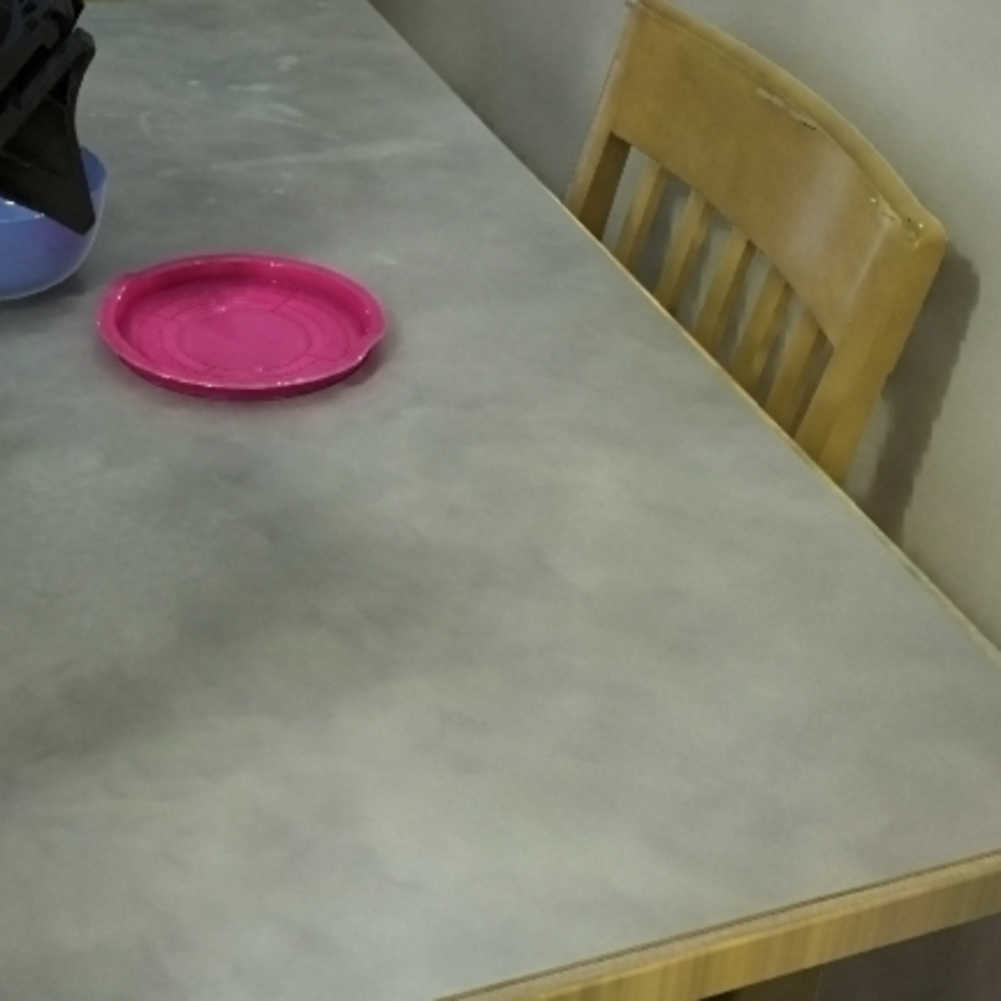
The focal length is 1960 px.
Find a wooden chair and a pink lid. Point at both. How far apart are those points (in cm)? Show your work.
Wooden chair: pixel (846, 216), depth ≈ 124.3 cm
Pink lid: pixel (225, 346), depth ≈ 122.6 cm
Offset across the image ≈ 39.9 cm
Depth offset = 124.3 - 122.6 = 1.7 cm
Distance = √(offset across the image² + depth offset²) = √(39.9² + 1.7²) = 39.9 cm
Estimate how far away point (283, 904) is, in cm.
82.9
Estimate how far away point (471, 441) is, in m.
1.17
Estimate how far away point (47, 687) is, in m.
0.93
